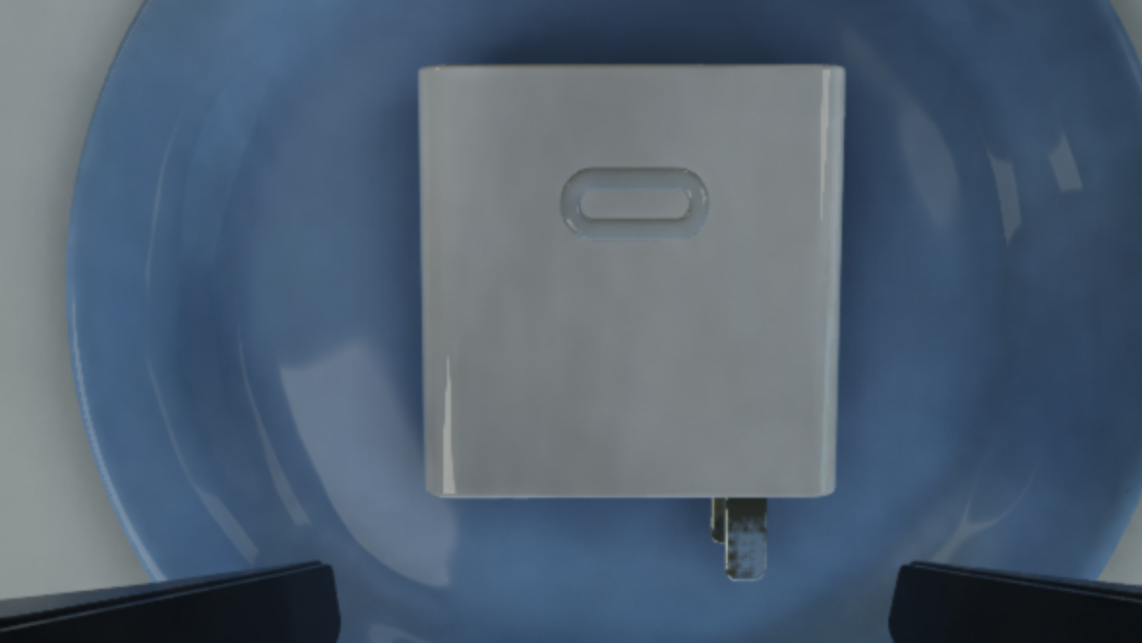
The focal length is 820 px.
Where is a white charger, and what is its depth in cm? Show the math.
Position in the image: (593, 244)
Edges: (631, 63), (631, 497)
Span in pixels = 497 − 63 = 434 px
Physical span ≈ 5.9 cm
Depth = focal length × physical span ÷ span in pixels = 820 × 5.9 ÷ 434 = 11.1 cm
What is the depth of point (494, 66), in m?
0.110
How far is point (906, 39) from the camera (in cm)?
13.7
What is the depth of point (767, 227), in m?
0.112
